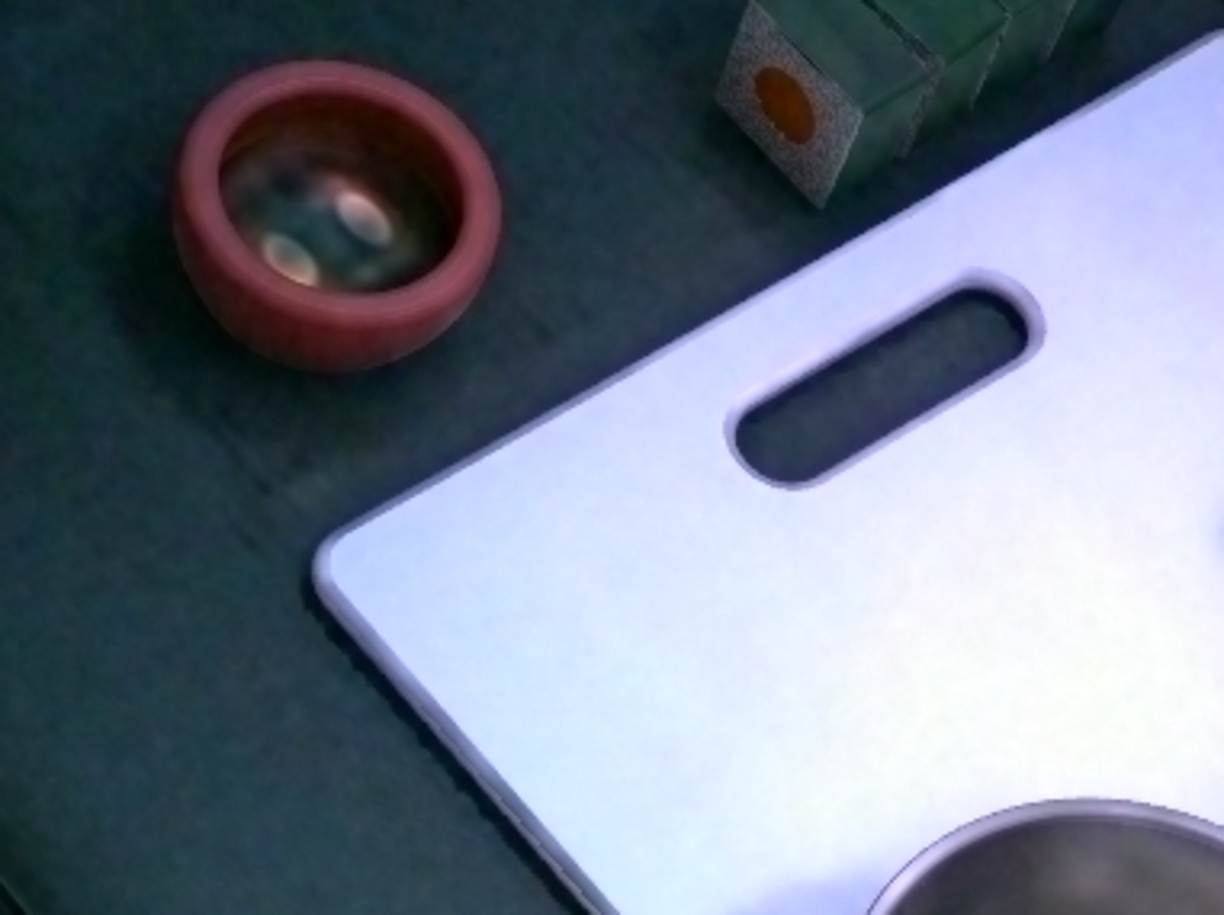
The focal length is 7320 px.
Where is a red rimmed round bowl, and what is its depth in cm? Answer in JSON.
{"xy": [374, 261], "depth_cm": 155.4}
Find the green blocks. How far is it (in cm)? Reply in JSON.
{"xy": [830, 65], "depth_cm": 157.9}
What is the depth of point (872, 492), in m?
1.562
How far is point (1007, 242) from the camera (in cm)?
160.7
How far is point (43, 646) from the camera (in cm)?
149.8
